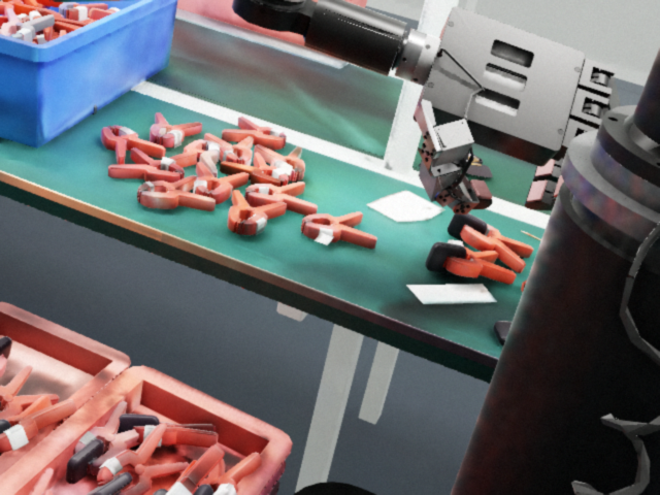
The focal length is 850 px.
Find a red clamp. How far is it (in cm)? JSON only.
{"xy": [517, 249], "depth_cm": 96.6}
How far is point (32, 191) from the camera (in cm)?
91.4
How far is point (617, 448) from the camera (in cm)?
53.6
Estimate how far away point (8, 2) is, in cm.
118.2
